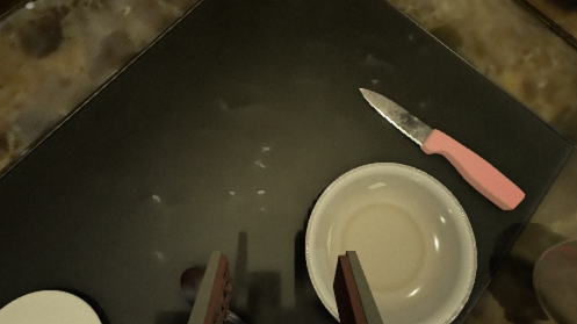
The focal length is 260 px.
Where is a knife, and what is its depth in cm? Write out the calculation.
Position in the image: (488, 181)
Edges: (362, 88), (518, 203)
Apparent size = √((518 - 362)² + (203 - 88)²) = 194 px
Real size ≈ 18.3 cm
Distance from the camera = focal length · real size / apparent size = 260 · 18.3 / 194 = 24.5 cm
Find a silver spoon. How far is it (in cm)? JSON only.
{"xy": [240, 323], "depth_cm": 21.4}
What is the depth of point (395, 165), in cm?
22.8
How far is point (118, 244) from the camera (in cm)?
22.3
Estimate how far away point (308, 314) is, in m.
0.222
